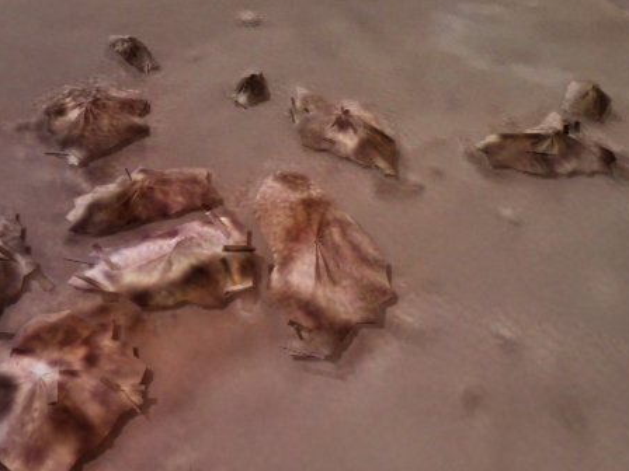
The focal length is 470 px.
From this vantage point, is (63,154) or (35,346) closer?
(35,346)

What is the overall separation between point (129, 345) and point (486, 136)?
95mm

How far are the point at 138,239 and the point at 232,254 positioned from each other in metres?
0.019

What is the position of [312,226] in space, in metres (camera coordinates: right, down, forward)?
(0.000, -0.002, 0.094)

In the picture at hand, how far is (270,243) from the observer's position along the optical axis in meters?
0.094

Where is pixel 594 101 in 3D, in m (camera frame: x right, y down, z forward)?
(0.075, -0.036, 0.127)

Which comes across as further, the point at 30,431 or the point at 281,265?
the point at 281,265

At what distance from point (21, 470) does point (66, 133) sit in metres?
0.072

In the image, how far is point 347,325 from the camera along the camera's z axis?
8.5cm

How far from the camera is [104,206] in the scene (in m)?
0.096

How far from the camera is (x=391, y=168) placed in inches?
4.29

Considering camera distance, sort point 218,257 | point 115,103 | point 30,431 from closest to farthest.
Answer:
1. point 30,431
2. point 218,257
3. point 115,103

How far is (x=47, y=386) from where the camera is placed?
71 mm

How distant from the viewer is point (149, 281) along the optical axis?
8.6cm

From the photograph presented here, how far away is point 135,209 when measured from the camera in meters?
0.097

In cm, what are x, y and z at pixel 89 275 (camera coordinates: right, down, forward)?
(-4.2, 0.7, 8.7)

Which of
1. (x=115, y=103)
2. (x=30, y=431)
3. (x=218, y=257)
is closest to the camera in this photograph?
(x=30, y=431)

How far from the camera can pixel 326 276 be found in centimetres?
8.7

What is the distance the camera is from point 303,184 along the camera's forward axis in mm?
104

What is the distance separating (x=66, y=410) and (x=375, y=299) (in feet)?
0.176

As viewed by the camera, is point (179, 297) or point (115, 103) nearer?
point (179, 297)

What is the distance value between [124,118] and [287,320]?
2.60 inches
